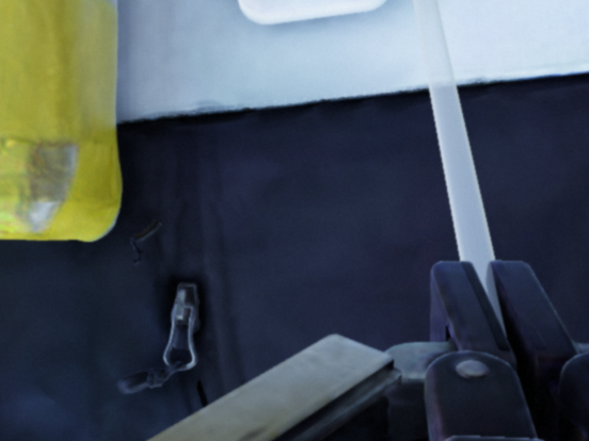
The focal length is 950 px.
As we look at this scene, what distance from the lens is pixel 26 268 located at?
33.7 cm

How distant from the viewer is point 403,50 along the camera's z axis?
32.8cm

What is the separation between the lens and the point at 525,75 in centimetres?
32.6

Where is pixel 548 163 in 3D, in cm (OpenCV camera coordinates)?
(8.7, -2.0, 32.9)

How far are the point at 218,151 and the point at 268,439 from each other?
230 mm

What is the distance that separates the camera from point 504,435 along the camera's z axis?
0.108 metres

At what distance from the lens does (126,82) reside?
0.330 m

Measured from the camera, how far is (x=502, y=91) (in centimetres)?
32.6

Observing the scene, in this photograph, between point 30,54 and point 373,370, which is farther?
point 30,54

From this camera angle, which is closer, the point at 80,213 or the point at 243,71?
the point at 80,213

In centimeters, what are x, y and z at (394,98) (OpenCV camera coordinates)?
(3.4, -4.2, 33.0)

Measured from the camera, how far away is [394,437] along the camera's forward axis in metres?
0.119

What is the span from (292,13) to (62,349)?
14.3 centimetres

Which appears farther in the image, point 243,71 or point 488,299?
point 243,71

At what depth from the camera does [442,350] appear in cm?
13.9

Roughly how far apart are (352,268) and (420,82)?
0.068 m

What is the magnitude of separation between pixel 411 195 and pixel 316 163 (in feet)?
0.113
